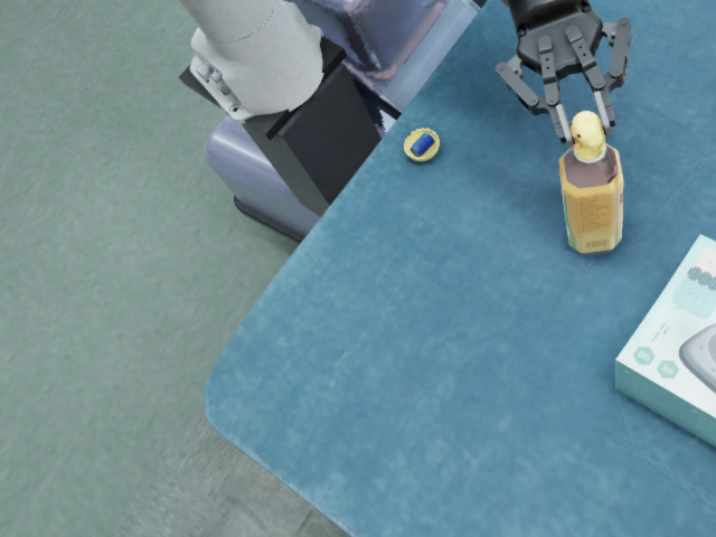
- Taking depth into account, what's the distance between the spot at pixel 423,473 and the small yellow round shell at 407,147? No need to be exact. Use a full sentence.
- The distance of the spot at pixel 423,473 from the small yellow round shell at 407,147 is about 17 inches.
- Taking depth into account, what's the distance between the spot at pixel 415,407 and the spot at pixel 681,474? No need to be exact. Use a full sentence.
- The distance of the spot at pixel 415,407 from the spot at pixel 681,474 is about 11 inches.
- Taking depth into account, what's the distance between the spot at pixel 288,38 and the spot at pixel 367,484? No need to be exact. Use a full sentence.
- The distance of the spot at pixel 288,38 from the spot at pixel 367,484 is about 23 inches.
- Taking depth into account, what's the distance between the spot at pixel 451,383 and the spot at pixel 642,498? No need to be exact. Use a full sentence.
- The distance of the spot at pixel 451,383 from the spot at pixel 642,498 is about 9 inches.
